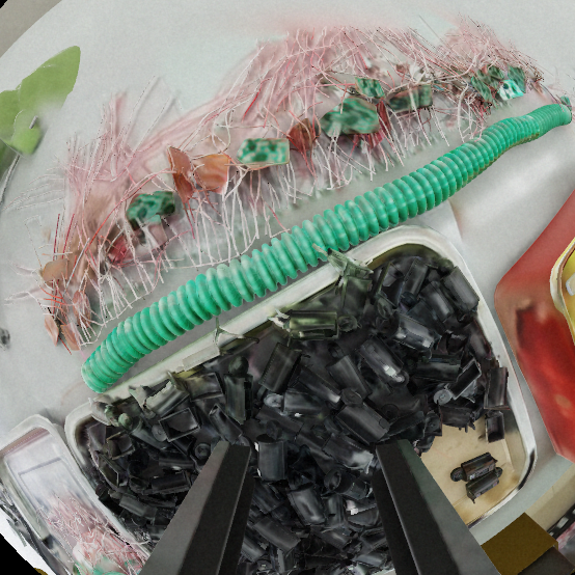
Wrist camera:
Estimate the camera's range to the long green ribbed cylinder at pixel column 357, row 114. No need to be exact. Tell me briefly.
15 centimeters, roughly.
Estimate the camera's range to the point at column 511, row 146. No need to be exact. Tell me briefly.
16 centimeters, roughly.
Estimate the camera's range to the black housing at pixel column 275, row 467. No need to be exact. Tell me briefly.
13 centimeters, roughly.
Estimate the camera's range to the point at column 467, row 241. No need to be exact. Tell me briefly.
17 centimeters, roughly.
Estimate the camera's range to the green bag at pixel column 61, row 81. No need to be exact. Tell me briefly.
21 centimeters, roughly.
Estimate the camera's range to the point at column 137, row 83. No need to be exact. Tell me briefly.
20 centimeters, roughly.
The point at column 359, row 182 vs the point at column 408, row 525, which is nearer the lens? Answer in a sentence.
That would be the point at column 408, row 525.
